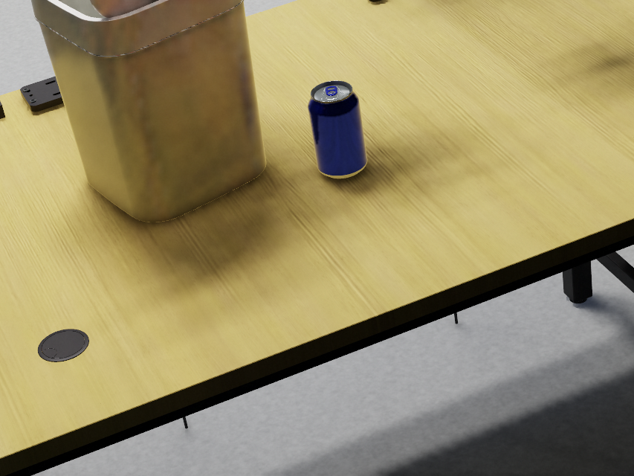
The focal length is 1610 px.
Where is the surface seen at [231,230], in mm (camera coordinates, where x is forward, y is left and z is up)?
(1985, 105, 10)

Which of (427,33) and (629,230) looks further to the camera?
(427,33)

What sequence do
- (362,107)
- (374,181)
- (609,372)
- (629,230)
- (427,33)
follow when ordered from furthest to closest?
(609,372)
(427,33)
(362,107)
(374,181)
(629,230)

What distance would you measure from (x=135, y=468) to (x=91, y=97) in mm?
987

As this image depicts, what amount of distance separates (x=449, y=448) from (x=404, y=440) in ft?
0.261

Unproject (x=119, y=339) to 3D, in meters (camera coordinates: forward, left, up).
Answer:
(1.831, 0.225, -0.115)

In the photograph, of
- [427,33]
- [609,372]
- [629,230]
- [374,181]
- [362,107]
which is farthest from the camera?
[609,372]

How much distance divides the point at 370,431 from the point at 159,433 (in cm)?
37.6

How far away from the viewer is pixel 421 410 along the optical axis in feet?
9.154

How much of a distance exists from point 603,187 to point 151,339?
575 millimetres

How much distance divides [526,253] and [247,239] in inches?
13.50

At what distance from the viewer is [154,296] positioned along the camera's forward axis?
189.2 centimetres

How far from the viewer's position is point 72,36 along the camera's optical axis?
191.0 cm

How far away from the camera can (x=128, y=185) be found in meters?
2.002

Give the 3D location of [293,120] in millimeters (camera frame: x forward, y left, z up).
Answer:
(2187, 32, 160)

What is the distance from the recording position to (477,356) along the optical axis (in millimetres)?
2889

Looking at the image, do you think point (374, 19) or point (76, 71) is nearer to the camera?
point (76, 71)

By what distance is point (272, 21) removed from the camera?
8.007 feet

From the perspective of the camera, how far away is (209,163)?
6.617ft

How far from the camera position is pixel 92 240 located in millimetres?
2009

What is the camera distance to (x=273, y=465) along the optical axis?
2.724m

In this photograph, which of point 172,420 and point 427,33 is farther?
point 427,33

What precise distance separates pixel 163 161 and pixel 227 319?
0.815ft
